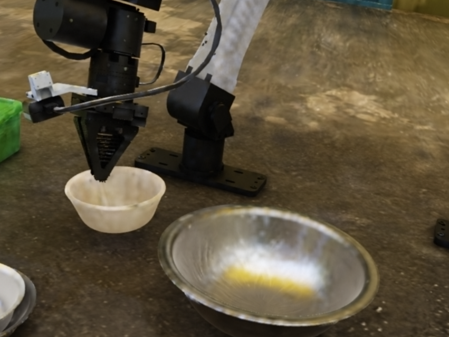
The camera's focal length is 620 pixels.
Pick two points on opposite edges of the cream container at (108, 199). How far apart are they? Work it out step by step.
Physical size ≈ 9.8 cm
Edge pixels: (70, 199), (159, 199)
Size in pixels = 159 − 70 = 89 px
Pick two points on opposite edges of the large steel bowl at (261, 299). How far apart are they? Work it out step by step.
Physical size ≈ 21.1 cm
Edge pixels: (157, 253), (374, 296)
Size in pixels = √((374 − 157)² + (296 − 253)²) = 221 px
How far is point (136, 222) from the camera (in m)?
0.710
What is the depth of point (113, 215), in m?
0.687
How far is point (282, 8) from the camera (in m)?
2.591
